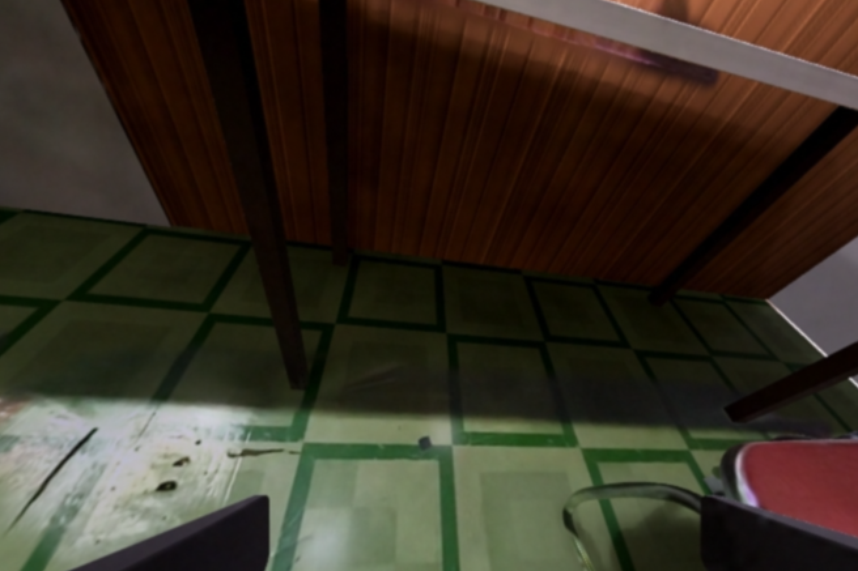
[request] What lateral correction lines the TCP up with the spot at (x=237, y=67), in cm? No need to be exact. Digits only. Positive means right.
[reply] -18
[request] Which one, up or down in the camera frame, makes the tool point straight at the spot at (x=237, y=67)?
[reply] up
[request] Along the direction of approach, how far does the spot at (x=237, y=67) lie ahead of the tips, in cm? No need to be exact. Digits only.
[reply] 20
